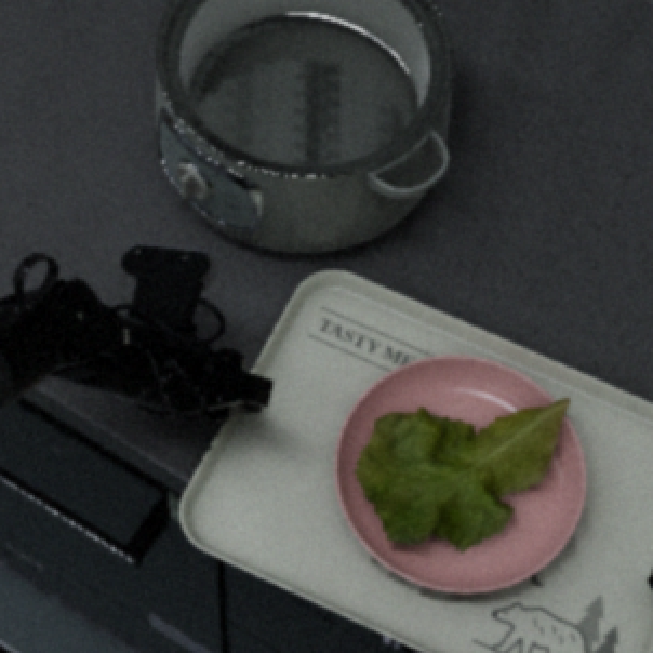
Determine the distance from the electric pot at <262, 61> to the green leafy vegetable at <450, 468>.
1.3 feet

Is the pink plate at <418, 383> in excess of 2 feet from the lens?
yes

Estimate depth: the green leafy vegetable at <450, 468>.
4.1 feet

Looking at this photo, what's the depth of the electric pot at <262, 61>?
4.5 feet

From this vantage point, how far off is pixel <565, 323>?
4.4 feet

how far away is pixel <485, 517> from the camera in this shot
4.0 feet

